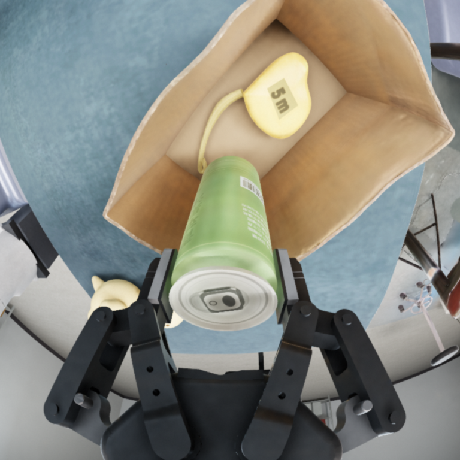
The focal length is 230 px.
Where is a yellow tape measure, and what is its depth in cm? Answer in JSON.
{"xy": [285, 79], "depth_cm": 19.6}
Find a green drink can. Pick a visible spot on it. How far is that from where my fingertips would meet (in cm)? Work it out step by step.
Where the fingertips would meet: at (225, 263), depth ≈ 13.2 cm
Green drink can: at (214, 266), depth ≈ 9.5 cm
Ahead = object depth - fingertip depth = 9.5 - 13.2 = -3.7 cm
Right of the fingertips ≈ -0.3 cm
Down from the fingertips ≈ -0.4 cm
Total distance = √(ahead² + right² + down²) = √((-3.7)² + (-0.3)² + (-0.4)²) = 3.7 cm
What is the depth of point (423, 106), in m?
0.117
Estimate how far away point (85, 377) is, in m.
0.065
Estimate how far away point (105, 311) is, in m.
0.089
